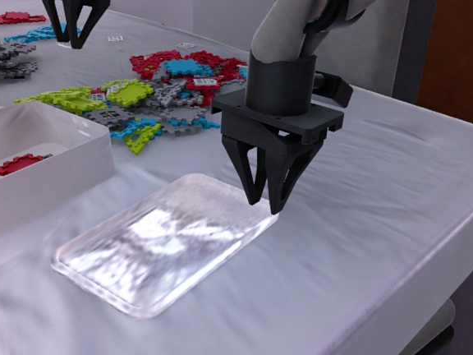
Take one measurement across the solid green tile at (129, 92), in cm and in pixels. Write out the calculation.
Actual span ≈ 5.0 cm
Edge pixels: (116, 101), (144, 84)
Span in the image = √((144 - 116)² + (101 - 84)²) = 33 px
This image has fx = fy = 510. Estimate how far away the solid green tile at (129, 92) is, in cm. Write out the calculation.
Distance = focal length · actual span / span in the image = 510 · 5.0 / 33 = 77.3 cm
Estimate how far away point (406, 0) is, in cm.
84.9
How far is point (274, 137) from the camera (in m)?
0.419
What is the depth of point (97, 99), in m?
0.767
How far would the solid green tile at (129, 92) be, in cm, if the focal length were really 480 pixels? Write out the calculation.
Distance = focal length · actual span / span in the image = 480 · 5.0 / 33 = 72.7 cm
